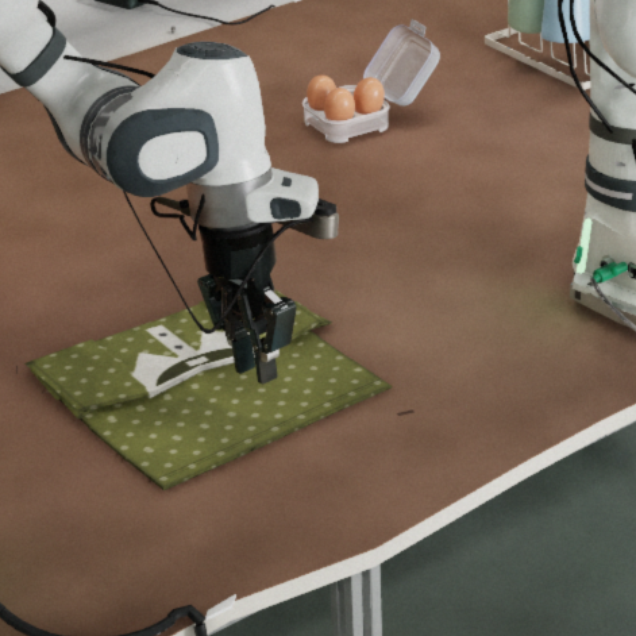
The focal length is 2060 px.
1. Please verify whether the lens is less than 530 cm from the egg carton at (405, 66). True or false?
true
2. Find the distance between the egg carton at (405, 66) and the spot at (484, 500).
About 95 cm, straight-line.
3. What's the camera's distance to the spot at (51, 278)?
Approximately 256 cm.
4. Estimate the distance between the camera and the spot at (286, 365).
235 cm or so.
5. Between the spot at (51, 278) and the spot at (423, 151), how far is it?
I'd say 57 cm.
6. What depth would a depth sensor at the camera report for the spot at (85, 211)?
I'd say 271 cm.
